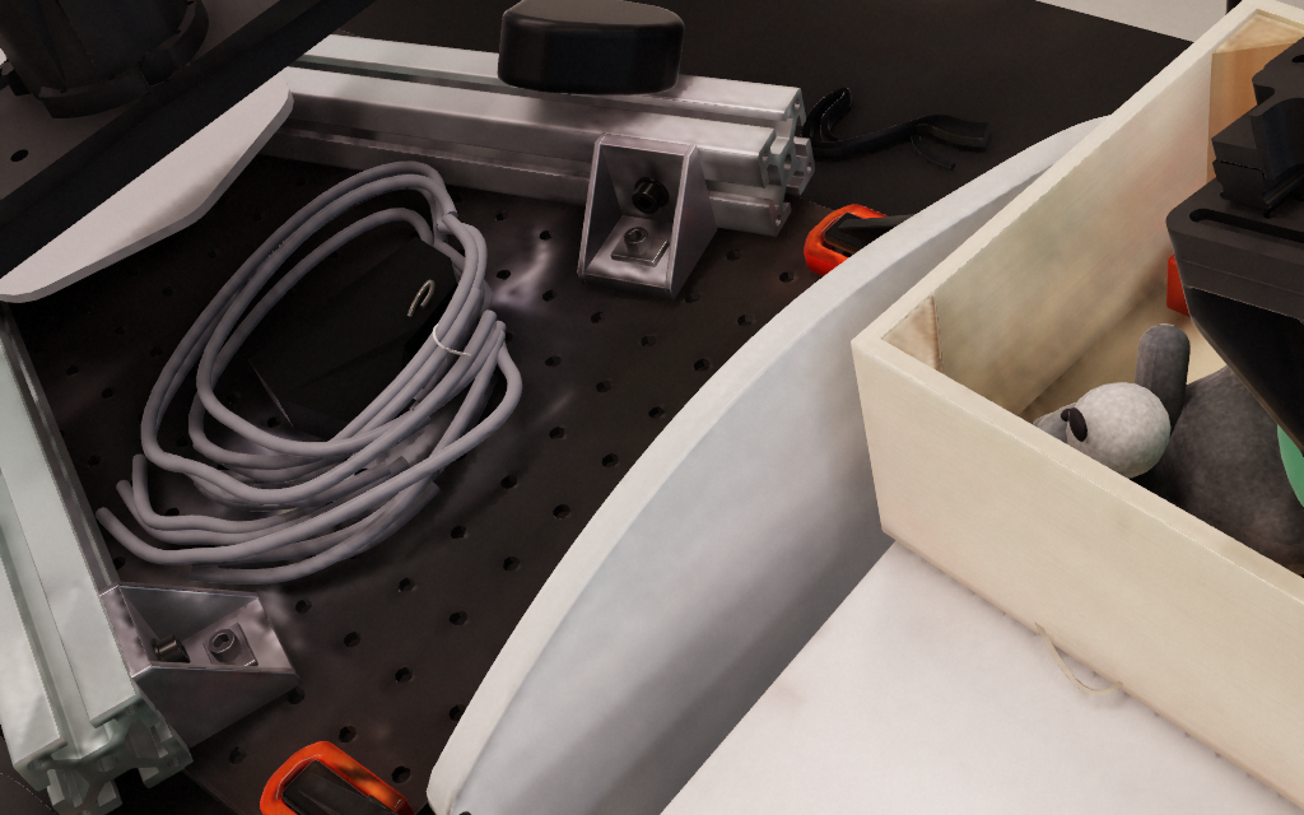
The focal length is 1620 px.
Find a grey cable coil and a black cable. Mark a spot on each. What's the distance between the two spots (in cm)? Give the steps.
Grey cable coil: pixel (436, 298), depth ≈ 59.0 cm
Black cable: pixel (945, 125), depth ≈ 63.7 cm
Gap across the image ≈ 20.6 cm
Depth gap = 63.7 - 59.0 = 4.7 cm
Distance = √(gap across the image² + depth gap²) = √(20.6² + 4.7²) = 21.1 cm
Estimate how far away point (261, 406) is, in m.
0.605
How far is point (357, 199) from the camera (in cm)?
64.2
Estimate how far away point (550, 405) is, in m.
0.572
